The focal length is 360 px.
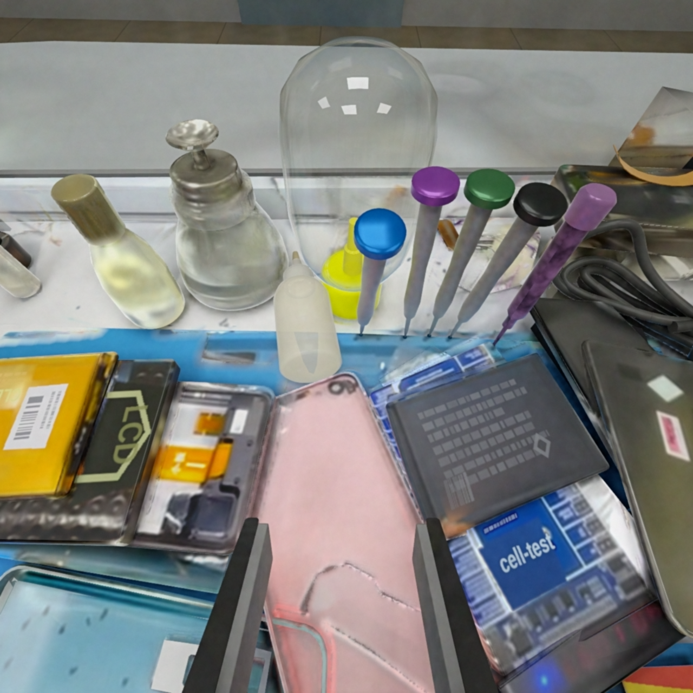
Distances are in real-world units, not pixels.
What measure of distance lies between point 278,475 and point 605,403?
0.176 m

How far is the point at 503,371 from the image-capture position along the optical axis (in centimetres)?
20.0

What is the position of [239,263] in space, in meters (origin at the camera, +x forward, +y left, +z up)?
(0.220, 0.066, 0.051)

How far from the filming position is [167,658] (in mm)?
152

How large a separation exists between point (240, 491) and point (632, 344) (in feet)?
0.780

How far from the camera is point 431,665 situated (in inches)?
3.61

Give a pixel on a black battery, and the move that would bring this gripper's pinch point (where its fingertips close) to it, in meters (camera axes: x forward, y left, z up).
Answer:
(452, 433), offset (0.067, -0.055, 0.018)

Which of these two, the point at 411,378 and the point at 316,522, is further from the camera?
the point at 411,378

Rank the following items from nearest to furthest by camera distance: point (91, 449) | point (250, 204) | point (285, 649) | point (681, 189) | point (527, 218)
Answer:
point (527, 218) → point (285, 649) → point (91, 449) → point (250, 204) → point (681, 189)

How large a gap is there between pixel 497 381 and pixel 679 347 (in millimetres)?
134

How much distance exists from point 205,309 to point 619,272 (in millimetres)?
282

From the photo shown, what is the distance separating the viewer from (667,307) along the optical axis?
0.752 ft

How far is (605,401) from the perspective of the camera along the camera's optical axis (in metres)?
0.187

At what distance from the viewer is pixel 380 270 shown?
14.5 centimetres

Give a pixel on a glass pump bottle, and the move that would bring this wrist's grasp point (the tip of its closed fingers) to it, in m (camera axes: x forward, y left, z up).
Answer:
(248, 268), offset (0.109, 0.060, 0.112)

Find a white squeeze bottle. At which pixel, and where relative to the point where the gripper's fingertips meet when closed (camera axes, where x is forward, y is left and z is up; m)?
(315,323), offset (0.088, 0.016, 0.076)

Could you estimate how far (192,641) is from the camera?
0.157 m

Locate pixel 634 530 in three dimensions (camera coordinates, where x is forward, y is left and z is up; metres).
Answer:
(0.165, -0.133, -0.085)

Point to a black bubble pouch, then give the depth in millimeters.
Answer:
(104, 477), 167 millimeters

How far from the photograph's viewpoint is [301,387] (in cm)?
21.3

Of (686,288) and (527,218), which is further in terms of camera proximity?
(686,288)
